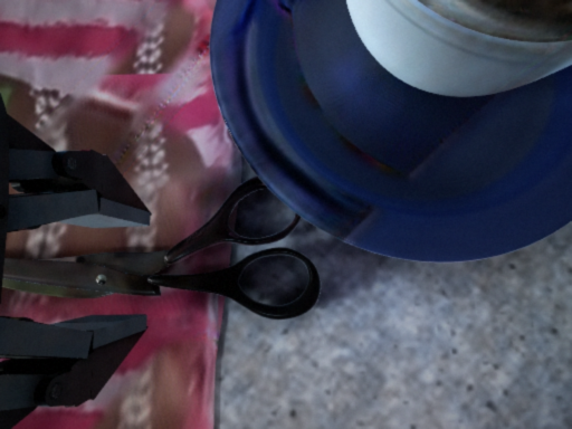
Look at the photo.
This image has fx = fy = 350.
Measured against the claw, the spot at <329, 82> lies right.
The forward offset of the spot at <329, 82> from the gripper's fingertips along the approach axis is 0.020 metres.
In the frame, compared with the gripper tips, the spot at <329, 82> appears higher.
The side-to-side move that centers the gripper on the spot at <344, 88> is 0.102 metres right.
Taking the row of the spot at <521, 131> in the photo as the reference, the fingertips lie below it.
